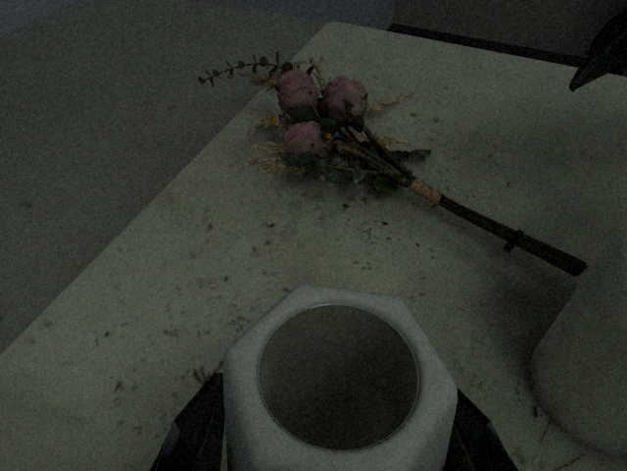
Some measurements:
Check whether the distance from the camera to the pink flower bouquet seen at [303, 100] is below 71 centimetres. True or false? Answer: True
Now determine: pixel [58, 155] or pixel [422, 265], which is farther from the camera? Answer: Pixel [58, 155]
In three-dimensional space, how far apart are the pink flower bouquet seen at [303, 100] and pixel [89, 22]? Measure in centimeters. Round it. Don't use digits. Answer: Forty-four centimetres
